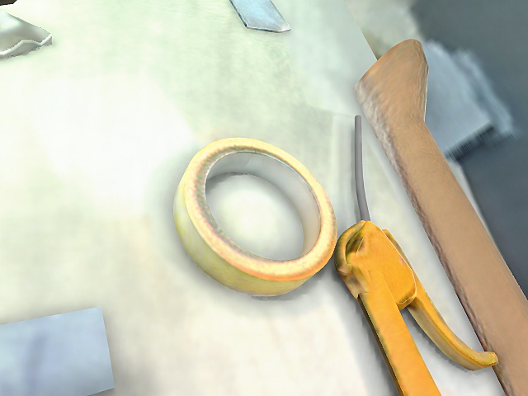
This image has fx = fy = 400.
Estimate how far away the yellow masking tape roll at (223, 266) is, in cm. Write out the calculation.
Physical span ≈ 9.2 cm
Edge pixels: (193, 157), (311, 276)
Apparent span = √((311 - 193)² + (276 - 157)²) = 168 px
Distance from the camera = focal length · physical span / apparent span = 400 · 9.2 / 168 = 21.9 cm
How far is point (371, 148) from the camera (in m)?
0.356
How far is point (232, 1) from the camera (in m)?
0.386
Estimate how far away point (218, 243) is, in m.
0.201
